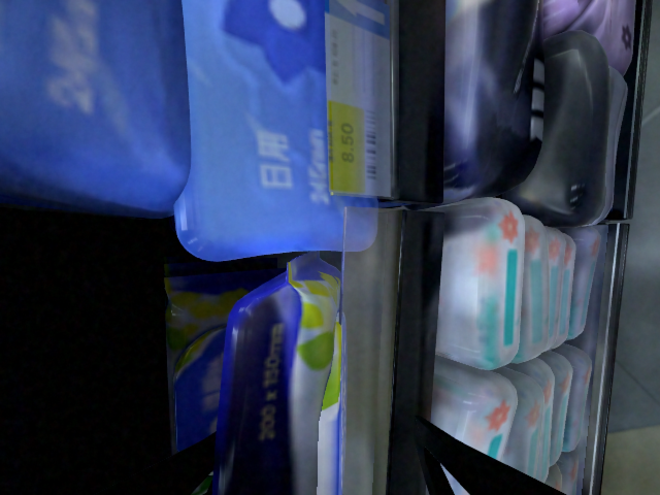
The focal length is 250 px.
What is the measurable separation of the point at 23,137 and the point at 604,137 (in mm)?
317

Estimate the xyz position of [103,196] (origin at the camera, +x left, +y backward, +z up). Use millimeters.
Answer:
(81, -89, 18)

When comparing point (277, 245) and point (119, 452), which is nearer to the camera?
point (277, 245)

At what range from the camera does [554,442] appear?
0.239 metres

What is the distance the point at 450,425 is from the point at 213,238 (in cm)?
21.0

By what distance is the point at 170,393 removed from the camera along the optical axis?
17.0cm

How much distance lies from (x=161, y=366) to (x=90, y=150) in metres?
0.453

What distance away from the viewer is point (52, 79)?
74 millimetres

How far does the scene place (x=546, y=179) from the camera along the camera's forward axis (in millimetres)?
206

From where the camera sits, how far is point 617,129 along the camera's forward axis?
9.37 inches

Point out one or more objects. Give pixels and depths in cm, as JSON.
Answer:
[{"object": "white wipes pack", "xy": [536, 297], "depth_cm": 19.2}]

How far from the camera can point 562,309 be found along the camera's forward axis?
0.239 m

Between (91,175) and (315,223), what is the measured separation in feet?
0.285

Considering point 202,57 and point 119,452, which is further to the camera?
point 119,452

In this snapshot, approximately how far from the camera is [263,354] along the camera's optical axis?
0.326 ft

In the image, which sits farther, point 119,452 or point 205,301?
point 119,452

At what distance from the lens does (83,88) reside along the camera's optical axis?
0.255 feet

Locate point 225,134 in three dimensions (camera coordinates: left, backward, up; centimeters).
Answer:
(4.4, -10.6, 4.8)
